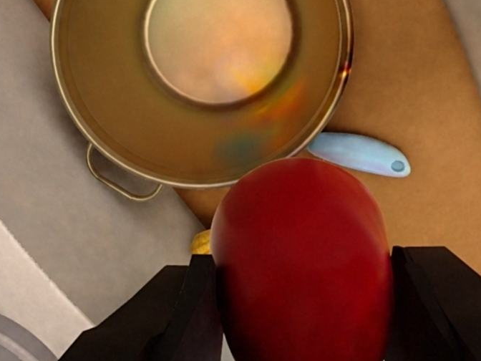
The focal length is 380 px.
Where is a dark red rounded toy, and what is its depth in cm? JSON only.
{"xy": [295, 216], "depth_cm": 6.7}
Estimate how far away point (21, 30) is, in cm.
11.1
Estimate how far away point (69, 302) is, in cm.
9.5
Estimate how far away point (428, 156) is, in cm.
15.7
